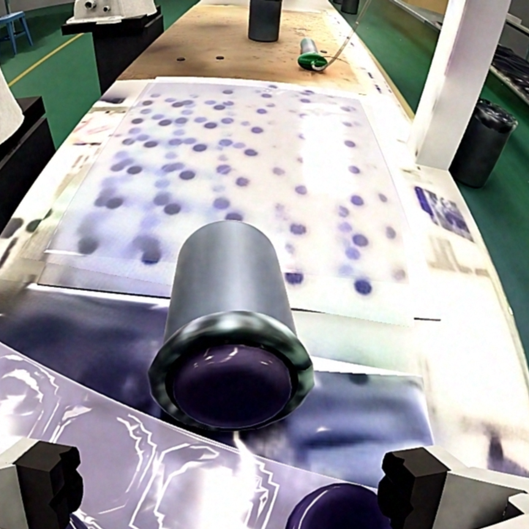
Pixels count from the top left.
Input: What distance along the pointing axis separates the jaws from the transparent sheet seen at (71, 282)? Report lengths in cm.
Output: 16.1
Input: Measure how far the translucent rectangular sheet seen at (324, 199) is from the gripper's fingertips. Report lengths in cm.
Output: 25.8
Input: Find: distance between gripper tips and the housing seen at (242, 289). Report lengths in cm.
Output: 8.2
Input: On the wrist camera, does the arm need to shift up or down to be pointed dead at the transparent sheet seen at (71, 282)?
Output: up
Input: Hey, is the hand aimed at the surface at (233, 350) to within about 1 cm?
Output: no
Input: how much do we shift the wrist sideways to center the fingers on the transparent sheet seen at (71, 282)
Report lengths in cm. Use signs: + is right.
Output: -10.8
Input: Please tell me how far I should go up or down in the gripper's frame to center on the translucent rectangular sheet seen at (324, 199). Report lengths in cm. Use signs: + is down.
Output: -11.6
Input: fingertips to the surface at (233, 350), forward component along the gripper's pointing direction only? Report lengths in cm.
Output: 4.9
